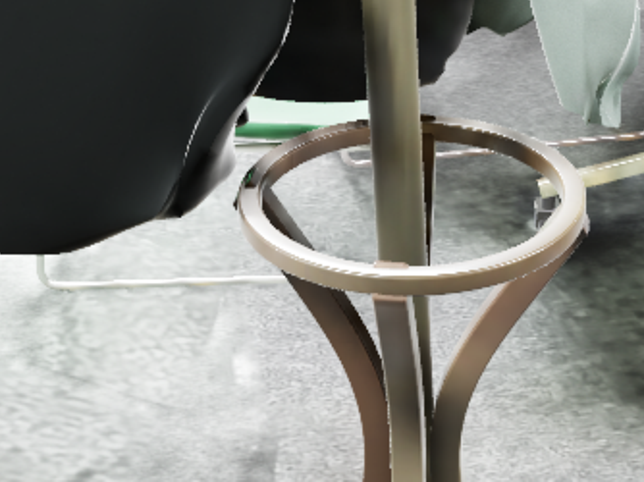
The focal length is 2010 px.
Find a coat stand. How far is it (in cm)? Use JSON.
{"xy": [417, 444], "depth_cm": 165.9}
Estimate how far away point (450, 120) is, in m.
1.713
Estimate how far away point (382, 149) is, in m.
1.568
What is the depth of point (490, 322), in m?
1.635
